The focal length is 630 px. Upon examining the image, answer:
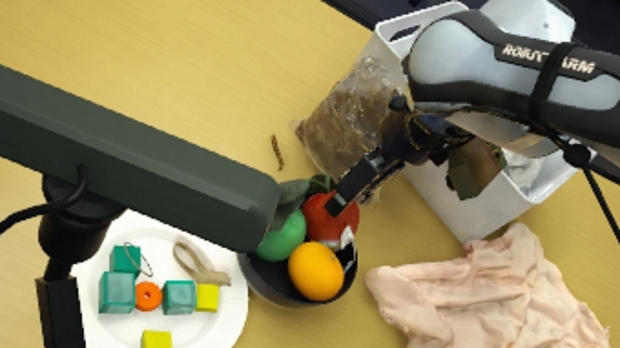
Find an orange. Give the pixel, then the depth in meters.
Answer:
[305, 268], 0.783 meters

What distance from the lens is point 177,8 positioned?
1.073 metres

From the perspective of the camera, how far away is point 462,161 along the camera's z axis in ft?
2.242

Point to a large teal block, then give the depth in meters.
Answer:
(110,296), 0.702 meters

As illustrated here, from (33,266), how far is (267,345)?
0.964 ft

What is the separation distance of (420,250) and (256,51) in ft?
1.452

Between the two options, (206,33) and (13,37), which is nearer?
(13,37)

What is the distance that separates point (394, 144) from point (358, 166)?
0.050 metres

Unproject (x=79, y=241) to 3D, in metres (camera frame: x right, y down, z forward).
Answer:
(-0.116, 0.034, 0.313)

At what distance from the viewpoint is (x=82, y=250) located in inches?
12.69

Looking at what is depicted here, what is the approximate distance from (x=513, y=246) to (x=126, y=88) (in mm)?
667

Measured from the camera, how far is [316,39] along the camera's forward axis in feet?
3.947

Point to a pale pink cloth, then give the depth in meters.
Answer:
[524, 343], 0.957 meters

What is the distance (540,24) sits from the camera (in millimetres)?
612

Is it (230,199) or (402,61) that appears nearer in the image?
(230,199)

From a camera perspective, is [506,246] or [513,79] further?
[506,246]

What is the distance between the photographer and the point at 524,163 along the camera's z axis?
116.2 centimetres

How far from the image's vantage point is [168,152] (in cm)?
28.8

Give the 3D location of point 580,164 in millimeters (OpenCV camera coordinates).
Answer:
(195, -7, 457)

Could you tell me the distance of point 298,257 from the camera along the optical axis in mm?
795

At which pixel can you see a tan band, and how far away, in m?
(219, 279), 0.789 m
